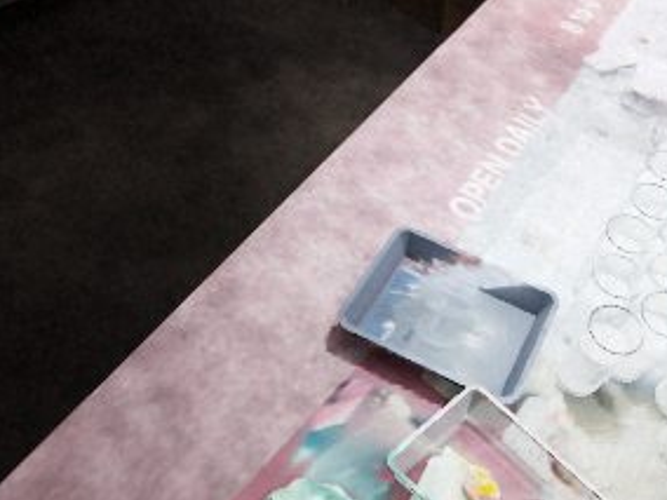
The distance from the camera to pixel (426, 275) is 91 cm.
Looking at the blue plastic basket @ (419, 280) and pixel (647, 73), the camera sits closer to the blue plastic basket @ (419, 280).
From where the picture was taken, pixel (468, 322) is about 85 cm away.
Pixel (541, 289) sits 82 cm from the camera.
